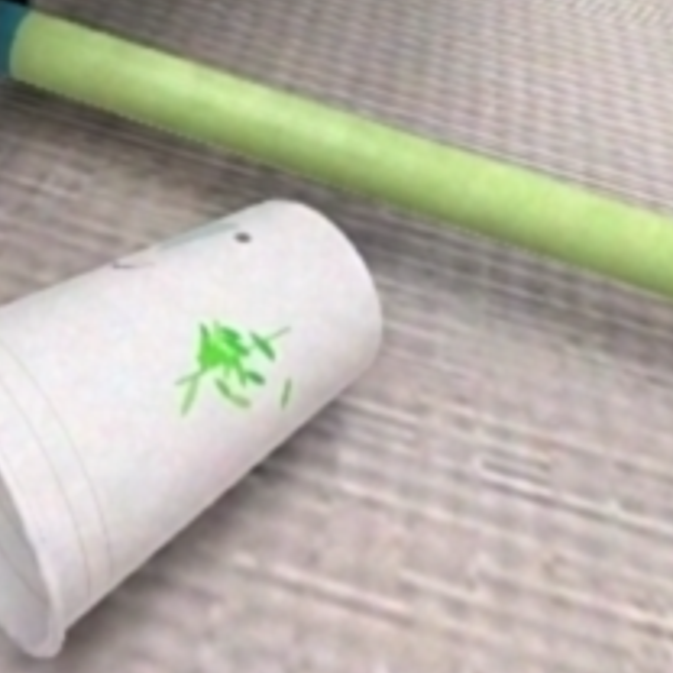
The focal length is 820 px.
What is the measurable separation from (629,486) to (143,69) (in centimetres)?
17.8

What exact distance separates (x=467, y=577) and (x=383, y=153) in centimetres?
11.0

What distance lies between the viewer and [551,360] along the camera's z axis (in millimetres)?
266

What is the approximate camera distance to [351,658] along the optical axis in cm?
20.2

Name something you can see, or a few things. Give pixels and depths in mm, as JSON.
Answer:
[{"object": "white paper cup", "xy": [88, 490], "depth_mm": 146}]

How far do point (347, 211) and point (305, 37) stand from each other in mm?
98

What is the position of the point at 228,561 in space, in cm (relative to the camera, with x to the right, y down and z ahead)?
(-2.7, 5.1, 20.4)

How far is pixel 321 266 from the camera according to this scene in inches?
7.59

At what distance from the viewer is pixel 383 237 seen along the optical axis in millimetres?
276

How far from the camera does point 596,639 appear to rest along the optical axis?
222mm

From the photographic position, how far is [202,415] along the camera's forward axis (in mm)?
164

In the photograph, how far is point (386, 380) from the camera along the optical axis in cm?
24.5

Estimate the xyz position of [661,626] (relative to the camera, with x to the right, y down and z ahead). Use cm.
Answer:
(7.7, 6.7, 22.9)

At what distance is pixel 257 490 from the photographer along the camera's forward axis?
216mm
